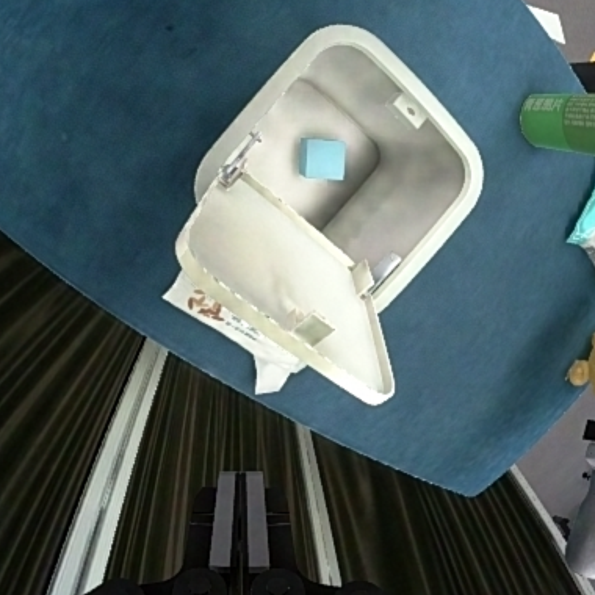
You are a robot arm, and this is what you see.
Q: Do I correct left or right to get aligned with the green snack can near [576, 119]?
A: right
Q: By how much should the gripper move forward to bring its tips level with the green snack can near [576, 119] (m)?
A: 0.196 metres
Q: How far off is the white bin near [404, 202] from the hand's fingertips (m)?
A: 0.247 metres
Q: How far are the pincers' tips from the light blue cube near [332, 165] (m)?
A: 0.283 metres
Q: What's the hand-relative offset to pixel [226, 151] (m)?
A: left: 0.009 metres, then up: 0.107 metres, then forward: 0.119 metres
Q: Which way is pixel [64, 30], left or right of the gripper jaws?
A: left
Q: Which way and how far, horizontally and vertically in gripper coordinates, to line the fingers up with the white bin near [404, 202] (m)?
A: right: 0.126 metres, then up: 0.073 metres
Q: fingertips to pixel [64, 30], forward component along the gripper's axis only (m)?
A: 0.273 metres
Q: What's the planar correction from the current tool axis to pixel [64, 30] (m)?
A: left: 0.186 metres, then up: 0.249 metres
